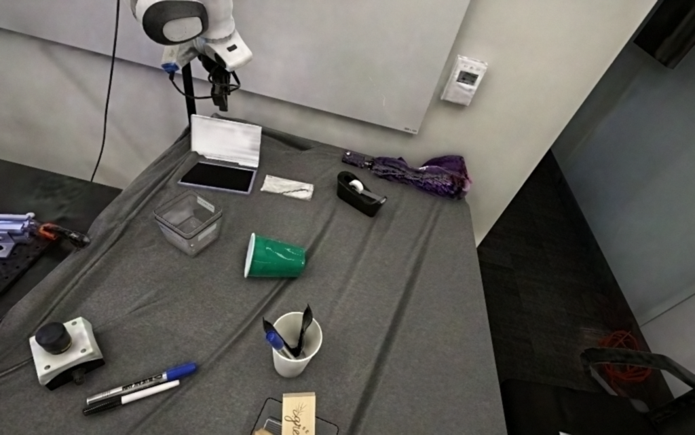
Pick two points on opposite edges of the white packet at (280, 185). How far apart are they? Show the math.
True span ≈ 13.9 cm
Endpoints: (264, 182), (312, 193)
Span in the image = √((312 − 264)² + (193 − 182)²) = 49 px
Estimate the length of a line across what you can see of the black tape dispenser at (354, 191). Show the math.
True span ≈ 14.7 cm
Endpoints: (337, 179), (379, 209)
Span in the image = √((379 − 337)² + (209 − 179)²) = 52 px
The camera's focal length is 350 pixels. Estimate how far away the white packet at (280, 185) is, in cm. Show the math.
Depth = focal length × true span / span in the image = 350 × 13.9 / 49 = 99.3 cm
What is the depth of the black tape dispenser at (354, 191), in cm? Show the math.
Depth = focal length × true span / span in the image = 350 × 14.7 / 52 = 98.9 cm
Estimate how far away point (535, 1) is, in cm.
84.4
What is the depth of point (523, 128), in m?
1.07
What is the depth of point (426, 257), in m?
0.94
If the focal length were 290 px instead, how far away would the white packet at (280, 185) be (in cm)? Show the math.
Depth = focal length × true span / span in the image = 290 × 13.9 / 49 = 82.3 cm
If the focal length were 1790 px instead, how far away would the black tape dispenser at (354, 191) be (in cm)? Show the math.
Depth = focal length × true span / span in the image = 1790 × 14.7 / 52 = 506.0 cm
